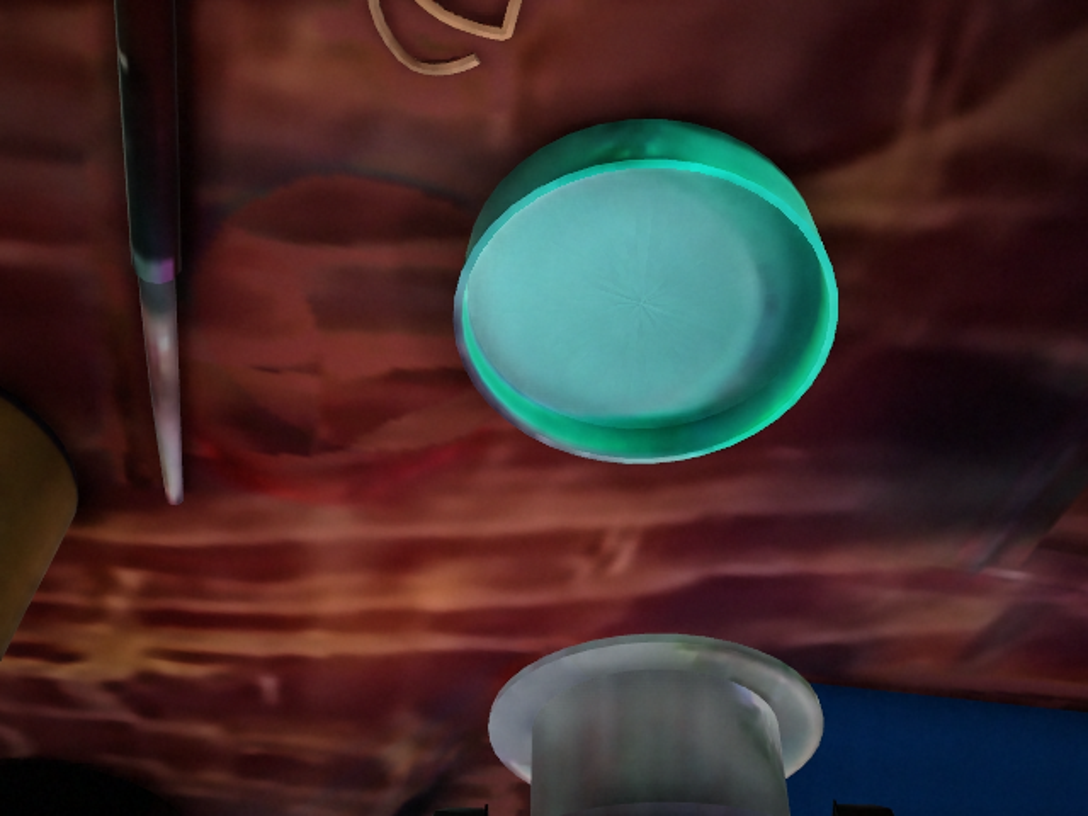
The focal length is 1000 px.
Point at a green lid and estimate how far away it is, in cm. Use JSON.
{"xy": [580, 267], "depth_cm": 17.5}
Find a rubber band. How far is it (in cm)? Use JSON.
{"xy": [442, 68], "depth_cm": 15.8}
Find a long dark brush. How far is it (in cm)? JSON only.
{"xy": [152, 160], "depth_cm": 16.3}
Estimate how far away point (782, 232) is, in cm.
16.8
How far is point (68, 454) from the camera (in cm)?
22.2
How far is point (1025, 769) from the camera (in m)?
0.26
